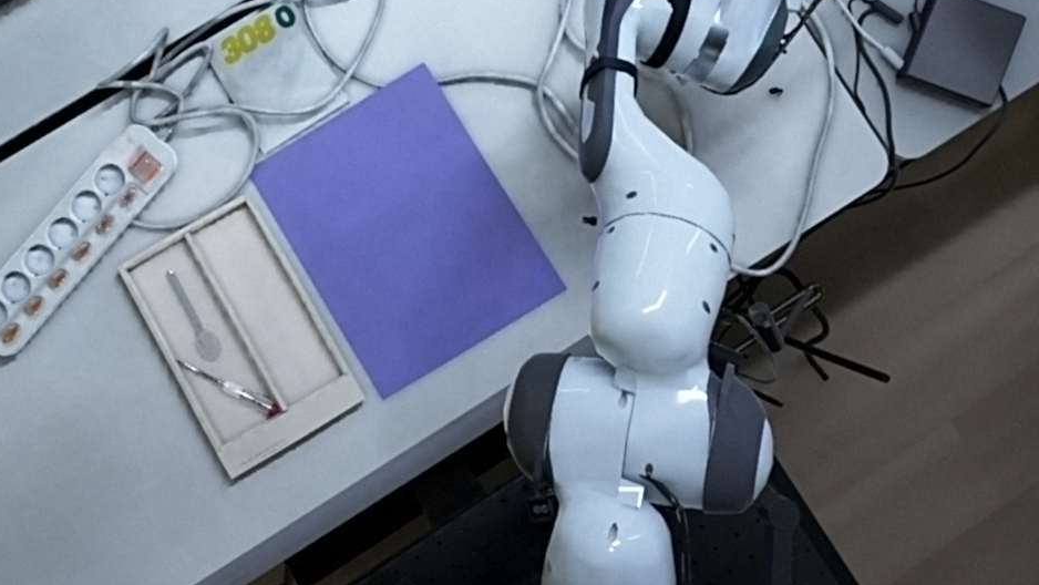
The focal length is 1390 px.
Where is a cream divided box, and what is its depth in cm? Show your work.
Location: (270, 327)
Endpoints: (180, 229), (298, 439)
Span in pixels = sqrt((298 - 180)^2 + (439 - 229)^2) = 241 px
Physical span ≈ 28.4 cm
Depth = focal length * physical span / span in pixels = 1390 * 28.4 / 241 = 163.8 cm
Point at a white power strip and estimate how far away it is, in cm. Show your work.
Location: (26, 300)
Endpoints: (54, 209), (103, 252)
Span in pixels = sqrt((103 - 54)^2 + (252 - 209)^2) = 65 px
Physical span ≈ 7.7 cm
Depth = focal length * physical span / span in pixels = 1390 * 7.7 / 65 = 164.7 cm
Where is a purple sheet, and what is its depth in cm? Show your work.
Location: (389, 234)
Endpoints: (335, 116), (475, 345)
Span in pixels = sqrt((475 - 335)^2 + (345 - 116)^2) = 268 px
Physical span ≈ 32.4 cm
Depth = focal length * physical span / span in pixels = 1390 * 32.4 / 268 = 168.0 cm
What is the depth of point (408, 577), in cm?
161.3
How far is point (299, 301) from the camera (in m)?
1.68
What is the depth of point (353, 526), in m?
2.30
